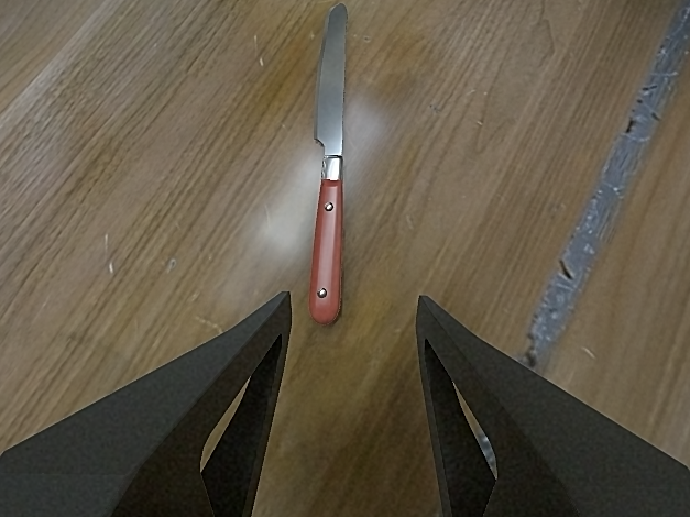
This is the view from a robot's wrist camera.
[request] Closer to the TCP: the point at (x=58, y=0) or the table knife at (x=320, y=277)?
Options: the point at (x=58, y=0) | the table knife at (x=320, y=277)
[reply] the table knife at (x=320, y=277)
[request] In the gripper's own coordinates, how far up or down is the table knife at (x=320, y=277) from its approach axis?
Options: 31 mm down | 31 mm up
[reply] 31 mm down
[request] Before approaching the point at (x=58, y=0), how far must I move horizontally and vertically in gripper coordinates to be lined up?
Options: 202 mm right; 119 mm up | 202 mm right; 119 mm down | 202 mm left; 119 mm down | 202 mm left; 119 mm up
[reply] 202 mm left; 119 mm up
